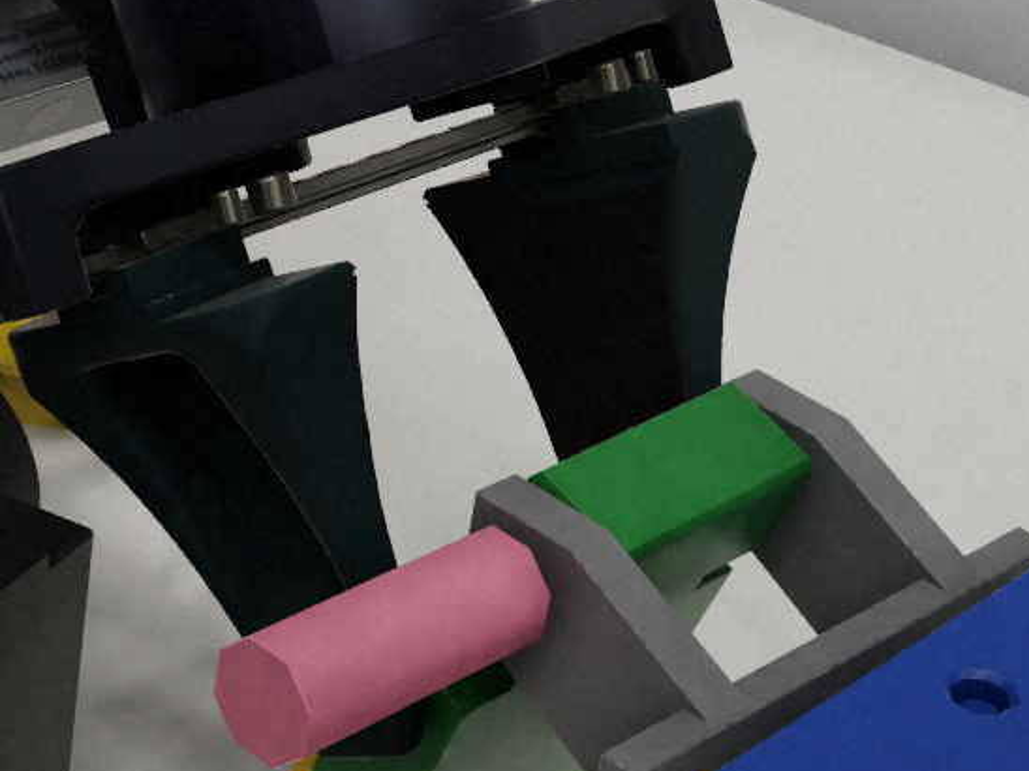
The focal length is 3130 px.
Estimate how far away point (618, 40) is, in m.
0.486
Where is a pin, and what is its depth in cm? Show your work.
Location: (404, 612)
Edges: (356, 587), (410, 705)
Apparent size = sqrt((410 - 356)^2 + (705 - 587)^2) = 130 px
Actual size: about 1.6 cm
Depth = focal length * actual size / apparent size = 3130 * 1.6 / 130 = 38.5 cm
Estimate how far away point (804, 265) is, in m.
0.717
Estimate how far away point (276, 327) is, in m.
0.397
